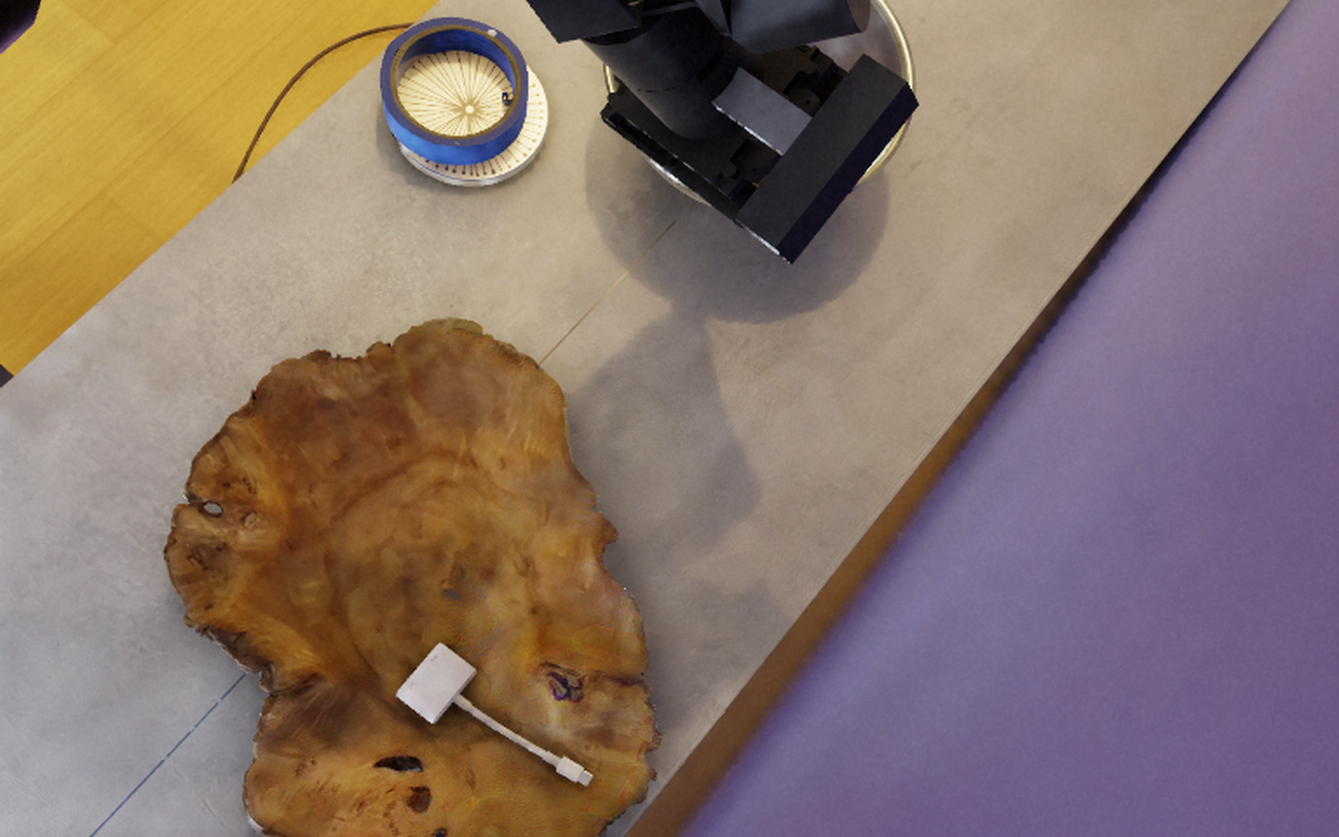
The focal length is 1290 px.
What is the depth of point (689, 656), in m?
0.763
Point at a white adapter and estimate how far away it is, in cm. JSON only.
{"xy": [424, 693], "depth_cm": 71.1}
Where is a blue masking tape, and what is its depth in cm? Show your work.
Position in the image: (415, 37)
Edge pixels: (454, 17), (454, 165)
Size in the image = 165 - 17 = 148 px
Real size ≈ 9.7 cm
Depth = focal length × real size / size in the image = 1290 × 9.7 / 148 = 84.5 cm
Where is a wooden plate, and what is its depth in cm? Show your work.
Position in the image: (414, 452)
Edge pixels: (230, 656), (604, 551)
Size in the image = √((604 - 230)² + (656 - 551)²) = 388 px
Real size ≈ 20.7 cm
Depth = focal length × real size / size in the image = 1290 × 20.7 / 388 = 68.8 cm
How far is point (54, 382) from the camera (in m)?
0.757
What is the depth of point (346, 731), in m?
0.703
